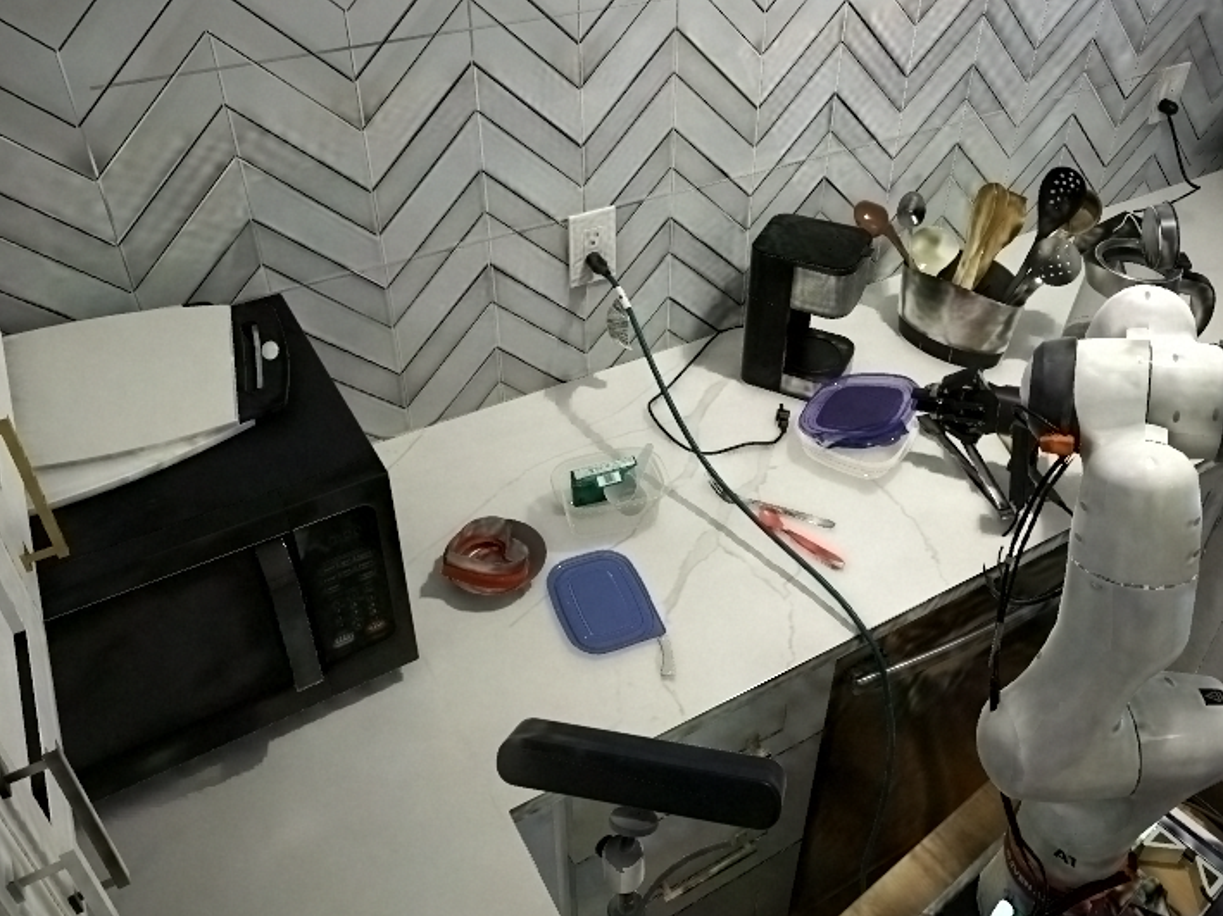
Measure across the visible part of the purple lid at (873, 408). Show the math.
Actual size ≈ 17.0 cm
Endpoints: (807, 402), (915, 412)
Size in pixels = √((915 - 807)² + (412 - 402)²) = 108 px
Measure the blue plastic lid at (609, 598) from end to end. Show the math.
Actual size ≈ 12.0 cm
Endpoints: (557, 616), (646, 586)
Size in pixels = √((646 - 557)² + (616 - 586)²) = 94 px
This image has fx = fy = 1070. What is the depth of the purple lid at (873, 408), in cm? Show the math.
Distance from the camera = focal length × actual size / size in pixels = 1070 × 17.0 / 108 = 168.4 cm
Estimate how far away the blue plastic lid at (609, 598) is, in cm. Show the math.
Distance from the camera = focal length × actual size / size in pixels = 1070 × 12.0 / 94 = 136.6 cm
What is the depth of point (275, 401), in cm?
112.0
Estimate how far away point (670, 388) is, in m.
1.724
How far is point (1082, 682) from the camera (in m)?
0.959
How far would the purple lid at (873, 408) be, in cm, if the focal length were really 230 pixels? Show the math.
Distance from the camera = focal length × actual size / size in pixels = 230 × 17.0 / 108 = 36.2 cm
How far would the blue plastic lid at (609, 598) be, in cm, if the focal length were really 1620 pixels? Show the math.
Distance from the camera = focal length × actual size / size in pixels = 1620 × 12.0 / 94 = 206.8 cm
